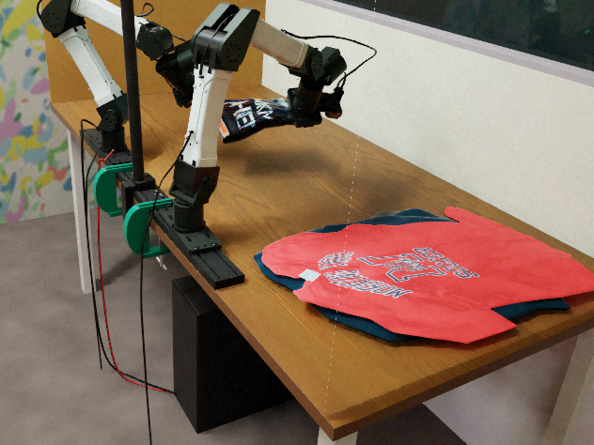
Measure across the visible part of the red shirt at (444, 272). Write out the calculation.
Actual span ≈ 60.9 cm
Opposite edges: (268, 246), (579, 293)
Span in the image = √((579 − 268)² + (293 − 246)²) = 315 px
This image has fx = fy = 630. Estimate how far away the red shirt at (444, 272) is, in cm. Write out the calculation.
Depth = focal length × actual span ÷ span in the image = 630 × 60.9 ÷ 315 = 121.8 cm
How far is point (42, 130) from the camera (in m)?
2.772
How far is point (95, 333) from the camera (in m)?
2.197
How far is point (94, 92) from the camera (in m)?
1.611
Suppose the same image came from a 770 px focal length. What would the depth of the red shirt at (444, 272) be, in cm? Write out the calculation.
Depth = focal length × actual span ÷ span in the image = 770 × 60.9 ÷ 315 = 148.9 cm
